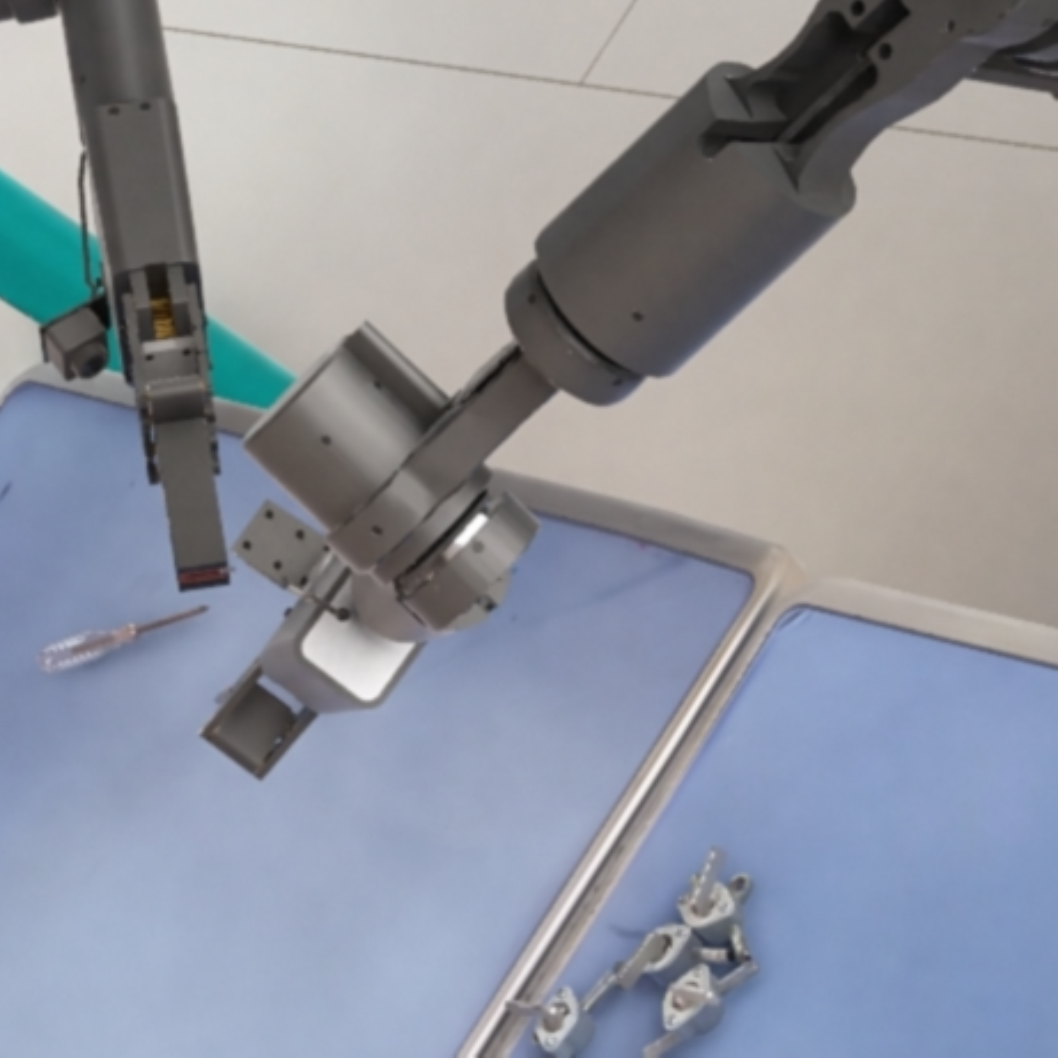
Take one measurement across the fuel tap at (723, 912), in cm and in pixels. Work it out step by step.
Real size ~ 3.0 cm
Opposite edges: (704, 937), (750, 879)
Size in pixels = sqrt((750 - 704)**2 + (937 - 879)**2) = 74 px
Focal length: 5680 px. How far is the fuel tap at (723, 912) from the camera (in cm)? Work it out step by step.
Distance from the camera = focal length * real size / size in pixels = 5680 * 3.0 / 74 = 230.3 cm
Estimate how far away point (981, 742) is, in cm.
222.8
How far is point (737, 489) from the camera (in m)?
3.663
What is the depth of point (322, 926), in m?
2.422
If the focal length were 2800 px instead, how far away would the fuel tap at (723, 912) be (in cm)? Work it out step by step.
Distance from the camera = focal length * real size / size in pixels = 2800 * 3.0 / 74 = 113.5 cm
